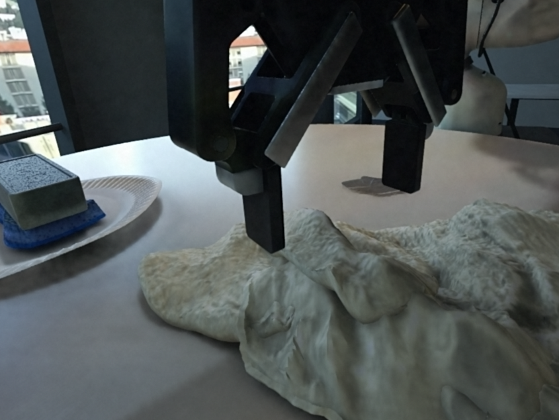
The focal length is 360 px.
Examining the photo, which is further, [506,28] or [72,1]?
[72,1]

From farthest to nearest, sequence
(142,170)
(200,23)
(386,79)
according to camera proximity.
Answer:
1. (142,170)
2. (386,79)
3. (200,23)

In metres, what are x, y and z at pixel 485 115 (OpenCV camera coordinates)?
(0.338, -0.156, 0.576)

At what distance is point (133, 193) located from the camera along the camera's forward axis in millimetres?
382

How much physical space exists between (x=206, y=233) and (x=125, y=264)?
0.07 metres

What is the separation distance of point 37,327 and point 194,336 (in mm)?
97

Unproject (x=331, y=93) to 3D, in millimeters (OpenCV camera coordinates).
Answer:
(21, -47, 141)

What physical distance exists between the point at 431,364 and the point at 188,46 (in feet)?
0.45

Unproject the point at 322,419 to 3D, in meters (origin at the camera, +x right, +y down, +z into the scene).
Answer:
(0.018, 0.088, 0.159)

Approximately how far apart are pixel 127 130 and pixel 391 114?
1984mm

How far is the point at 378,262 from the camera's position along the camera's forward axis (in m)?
0.16

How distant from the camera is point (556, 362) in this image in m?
0.14

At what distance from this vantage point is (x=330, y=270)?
0.16m

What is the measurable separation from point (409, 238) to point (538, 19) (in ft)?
1.57

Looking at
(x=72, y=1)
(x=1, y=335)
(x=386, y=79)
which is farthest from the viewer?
(x=72, y=1)

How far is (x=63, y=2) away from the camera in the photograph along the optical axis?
1.52 meters

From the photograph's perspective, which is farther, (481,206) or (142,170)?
(142,170)

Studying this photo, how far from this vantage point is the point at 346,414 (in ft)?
0.48

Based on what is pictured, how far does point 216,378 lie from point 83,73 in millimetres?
1868

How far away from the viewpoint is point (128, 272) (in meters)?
0.27

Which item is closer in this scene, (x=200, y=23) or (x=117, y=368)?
(x=200, y=23)

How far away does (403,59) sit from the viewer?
0.15 metres

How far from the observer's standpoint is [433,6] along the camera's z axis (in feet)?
0.52
